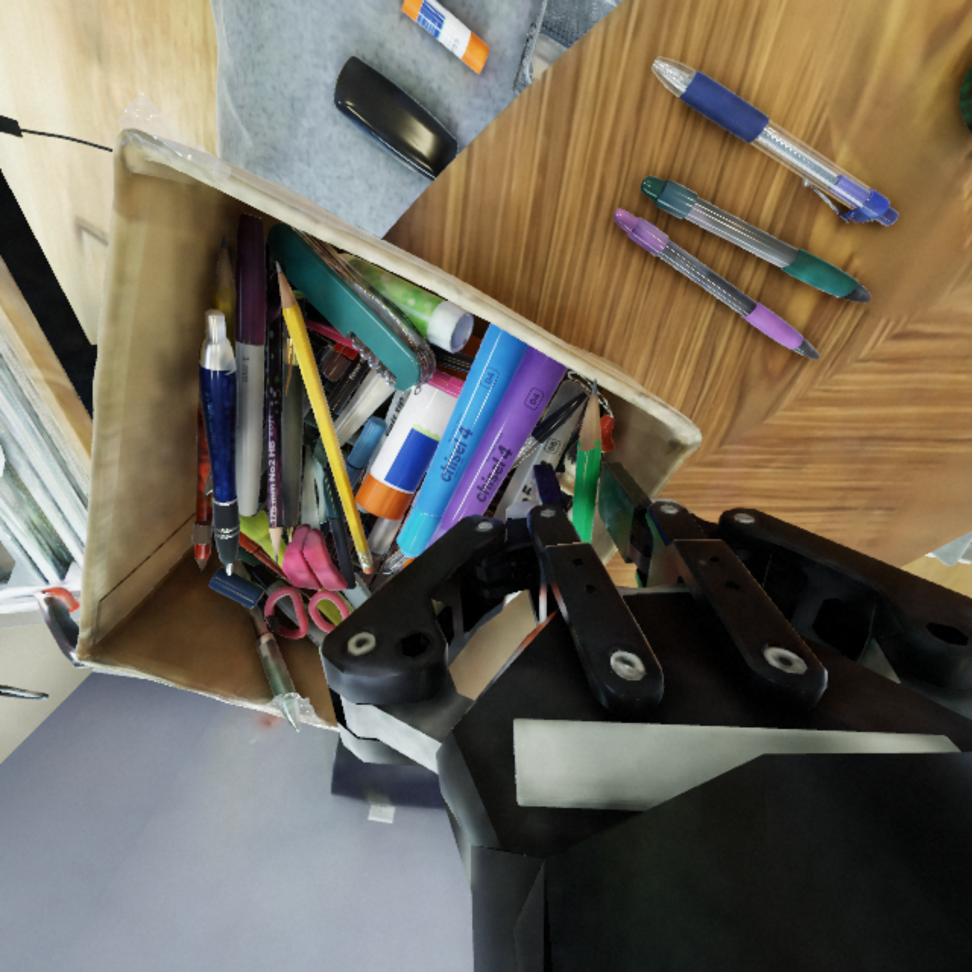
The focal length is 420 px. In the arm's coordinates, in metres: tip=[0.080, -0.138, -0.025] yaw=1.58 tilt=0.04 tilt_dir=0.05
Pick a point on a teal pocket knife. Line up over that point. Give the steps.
Teal pocket knife: at (407, 357)
Where the gripper would land: (555, 440)
Error right in the picture ≈ -0.066 m
Error up in the picture ≈ 0.045 m
Picture right, in the arm's axes = (cos(yaw), sin(yaw)) = (cos(1.58), sin(1.58)) = (-0.009, 1.000)
Picture up, in the arm's axes = (-sin(yaw), cos(yaw)) = (-1.000, -0.009)
Move = error right · picture right + error up · picture up = -0.066 · (-0.009, 1.000) + 0.045 · (-1.000, -0.009) = (-0.044, -0.066) m
Goal = tip + move = (0.080, -0.138) + (-0.044, -0.066) = (0.036, -0.204) m
Distance to move = √((-0.044)² + (-0.066)²) = 0.079 m
Lined up to begin with (within 0.02 m)? 0.079 ≥ 0.02, so no
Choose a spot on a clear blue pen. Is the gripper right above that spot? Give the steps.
Clear blue pen: at (846, 186)
Where the gripper would land: (555, 440)
Error right in the picture ≈ 0.136 m
Error up in the picture ≈ 0.106 m
Picture right, in the arm's axes = (cos(yaw), sin(yaw)) = (cos(1.58), sin(1.58)) = (-0.009, 1.000)
Picture up, in the arm's axes = (-sin(yaw), cos(yaw)) = (-1.000, -0.009)
Move = error right · picture right + error up · picture up = 0.136 · (-0.009, 1.000) + 0.106 · (-1.000, -0.009) = (-0.107, 0.135) m
Goal = tip + move = (0.080, -0.138) + (-0.107, 0.135) = (-0.027, -0.003) m
Distance to move = √((-0.107)² + 0.135²) = 0.172 m
Lined up (within 0.02 m)? 0.172 ≥ 0.02, so no
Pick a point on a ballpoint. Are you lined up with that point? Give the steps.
Ballpoint: at (214, 383)
Where the gripper would land: (555, 440)
Error right in the picture ≈ -0.146 m
Error up in the picture ≈ 0.036 m
Picture right, in the arm's axes = (cos(yaw), sin(yaw)) = (cos(1.58), sin(1.58)) = (-0.009, 1.000)
Picture up, in the arm's axes = (-sin(yaw), cos(yaw)) = (-1.000, -0.009)
Move = error right · picture right + error up · picture up = -0.146 · (-0.009, 1.000) + 0.036 · (-1.000, -0.009) = (-0.035, -0.146) m
Goal = tip + move = (0.080, -0.138) + (-0.035, -0.146) = (0.045, -0.284) m
Distance to move = √((-0.035)² + (-0.146)²) = 0.150 m
Lined up (within 0.02 m)? 0.150 ≥ 0.02, so no
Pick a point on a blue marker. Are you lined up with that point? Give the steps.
Blue marker: at (480, 392)
Where the gripper would land: (555, 440)
Error right in the picture ≈ -0.036 m
Error up in the picture ≈ 0.030 m
Picture right, in the arm's axes = (cos(yaw), sin(yaw)) = (cos(1.58), sin(1.58)) = (-0.009, 1.000)
Picture up, in the arm's axes = (-sin(yaw), cos(yaw)) = (-1.000, -0.009)
Move = error right · picture right + error up · picture up = -0.036 · (-0.009, 1.000) + 0.030 · (-1.000, -0.009) = (-0.030, -0.036) m
Goal = tip + move = (0.080, -0.138) + (-0.030, -0.036) = (0.050, -0.174) m
Distance to move = √((-0.030)² + (-0.036)²) = 0.047 m
Lined up (within 0.02 m)? 0.047 ≥ 0.02, so no
